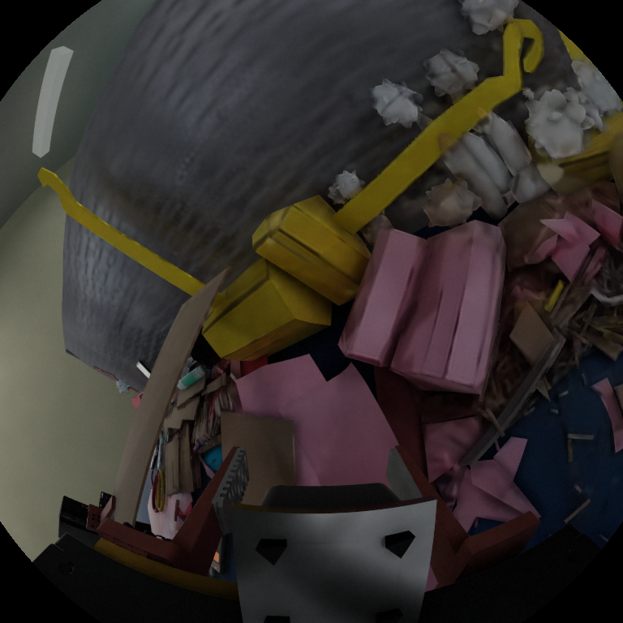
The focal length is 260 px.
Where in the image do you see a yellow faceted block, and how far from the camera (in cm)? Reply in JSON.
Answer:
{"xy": [309, 242], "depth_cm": 26.3}

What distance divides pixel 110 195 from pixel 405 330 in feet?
1.453

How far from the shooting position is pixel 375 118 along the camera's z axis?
228 millimetres

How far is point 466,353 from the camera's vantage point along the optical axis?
0.544ft

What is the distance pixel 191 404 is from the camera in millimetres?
496

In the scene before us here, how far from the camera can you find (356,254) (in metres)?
0.280

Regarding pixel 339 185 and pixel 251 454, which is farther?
pixel 251 454

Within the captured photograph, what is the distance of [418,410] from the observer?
0.224 meters

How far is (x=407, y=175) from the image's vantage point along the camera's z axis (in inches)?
9.12

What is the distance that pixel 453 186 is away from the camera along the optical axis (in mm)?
211

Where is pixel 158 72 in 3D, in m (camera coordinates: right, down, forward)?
(-0.182, -0.284, 0.173)

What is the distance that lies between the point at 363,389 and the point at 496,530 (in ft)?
0.657

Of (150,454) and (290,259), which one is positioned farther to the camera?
(290,259)

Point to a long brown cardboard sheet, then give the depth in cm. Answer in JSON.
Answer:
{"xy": [135, 450], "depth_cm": 20.0}

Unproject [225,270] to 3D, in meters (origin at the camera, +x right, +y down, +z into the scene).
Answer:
(-0.093, -0.045, 0.269)

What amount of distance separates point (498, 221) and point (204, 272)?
0.454m

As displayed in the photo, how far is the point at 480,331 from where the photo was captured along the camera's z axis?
0.547 feet

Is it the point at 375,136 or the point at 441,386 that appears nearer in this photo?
the point at 441,386

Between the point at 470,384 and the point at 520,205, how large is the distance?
20.9cm
